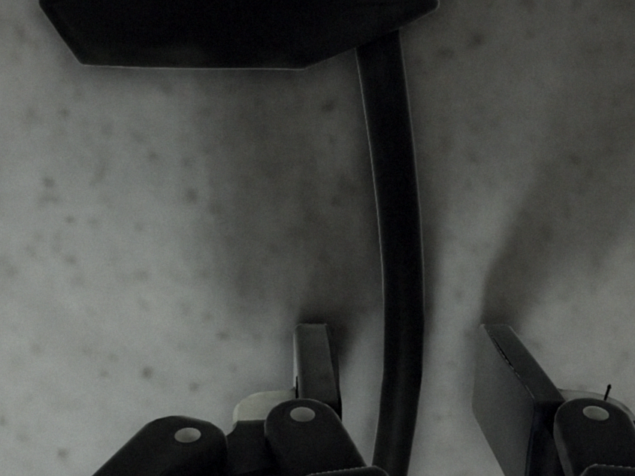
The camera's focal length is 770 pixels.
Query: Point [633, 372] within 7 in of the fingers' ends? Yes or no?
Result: Yes
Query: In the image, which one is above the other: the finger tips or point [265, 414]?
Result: The finger tips
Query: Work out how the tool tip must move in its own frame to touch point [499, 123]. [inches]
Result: Right: 0.8 in / up: 2.0 in / forward: 0.3 in
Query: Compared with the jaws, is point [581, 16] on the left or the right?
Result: Right
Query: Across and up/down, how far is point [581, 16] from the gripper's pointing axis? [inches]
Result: Right: 1.5 in / up: 2.9 in
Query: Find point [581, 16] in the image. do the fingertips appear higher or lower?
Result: Lower
